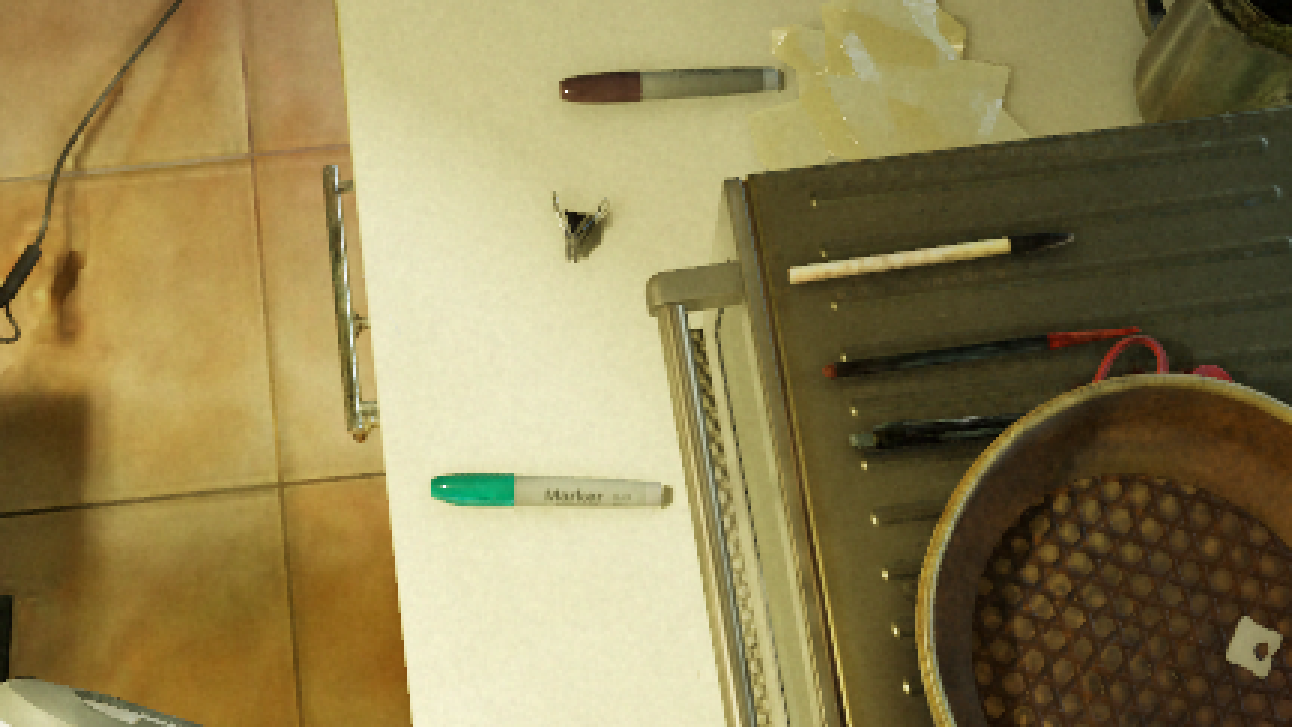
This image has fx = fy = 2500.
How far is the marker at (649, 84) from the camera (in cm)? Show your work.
Actual span ~ 13.8 cm
Edges: (559, 91), (777, 75)
Span in pixels = sqrt((777 - 559)**2 + (91 - 75)**2) = 219 px
Depth = focal length * actual span / span in pixels = 2500 * 13.8 / 219 = 157.5 cm
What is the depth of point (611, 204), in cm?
156.7
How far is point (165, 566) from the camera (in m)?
2.447
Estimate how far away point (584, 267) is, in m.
1.553
